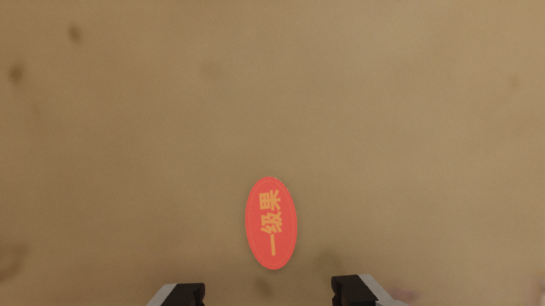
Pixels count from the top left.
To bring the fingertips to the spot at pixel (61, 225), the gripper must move one hundred thirty millimetres to the left, fifteen millimetres up and forty-four millimetres forward.
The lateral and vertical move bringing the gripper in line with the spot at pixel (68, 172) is one hundred twenty-eight millimetres to the left and forty-eight millimetres up.
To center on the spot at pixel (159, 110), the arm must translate left.
